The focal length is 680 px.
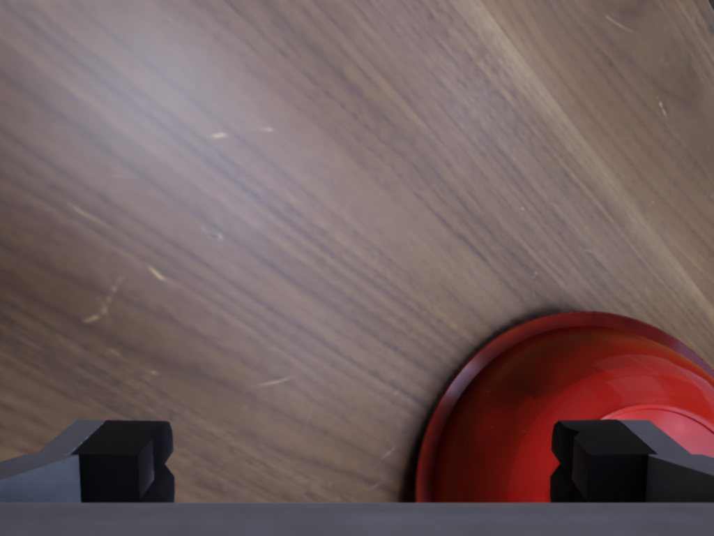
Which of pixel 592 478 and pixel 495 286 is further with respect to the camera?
pixel 495 286

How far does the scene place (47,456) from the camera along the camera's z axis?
94 millimetres

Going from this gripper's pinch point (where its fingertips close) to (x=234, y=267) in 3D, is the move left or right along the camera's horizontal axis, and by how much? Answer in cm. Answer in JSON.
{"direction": "left", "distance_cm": 4.6}

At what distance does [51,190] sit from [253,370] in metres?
0.098

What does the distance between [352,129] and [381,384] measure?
109 mm

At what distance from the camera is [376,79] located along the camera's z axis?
26.7 centimetres

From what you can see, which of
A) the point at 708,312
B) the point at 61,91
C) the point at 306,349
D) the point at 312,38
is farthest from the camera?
the point at 708,312

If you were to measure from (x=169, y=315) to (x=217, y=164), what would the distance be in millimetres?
56

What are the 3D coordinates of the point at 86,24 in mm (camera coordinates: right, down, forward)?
(-85, -76, 214)

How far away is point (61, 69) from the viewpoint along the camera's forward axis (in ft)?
0.697

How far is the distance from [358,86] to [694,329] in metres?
0.261

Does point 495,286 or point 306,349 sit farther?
point 495,286

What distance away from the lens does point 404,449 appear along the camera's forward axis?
307mm

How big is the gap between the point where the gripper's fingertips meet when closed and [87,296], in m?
0.148

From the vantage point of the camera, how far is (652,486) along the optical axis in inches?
3.70

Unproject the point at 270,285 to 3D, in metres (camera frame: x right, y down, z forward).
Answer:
(-0.033, 0.007, 0.260)

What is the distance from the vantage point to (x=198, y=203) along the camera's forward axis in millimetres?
241

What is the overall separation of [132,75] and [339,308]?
0.384ft

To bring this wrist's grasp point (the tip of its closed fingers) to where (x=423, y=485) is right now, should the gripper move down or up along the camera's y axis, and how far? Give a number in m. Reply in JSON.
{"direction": "down", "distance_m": 0.063}

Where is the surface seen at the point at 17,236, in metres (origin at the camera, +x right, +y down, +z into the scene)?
(-0.107, -0.010, 0.215)

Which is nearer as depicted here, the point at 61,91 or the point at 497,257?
the point at 61,91

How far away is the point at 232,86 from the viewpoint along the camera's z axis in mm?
240

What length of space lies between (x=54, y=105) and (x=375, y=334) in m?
0.150

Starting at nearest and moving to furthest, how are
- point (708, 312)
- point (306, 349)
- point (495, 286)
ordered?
point (306, 349), point (495, 286), point (708, 312)

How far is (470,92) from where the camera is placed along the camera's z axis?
0.290m

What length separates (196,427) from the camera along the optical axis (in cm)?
25.6

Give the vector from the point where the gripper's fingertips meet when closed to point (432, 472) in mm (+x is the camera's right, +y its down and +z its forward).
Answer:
(33, 58, 187)
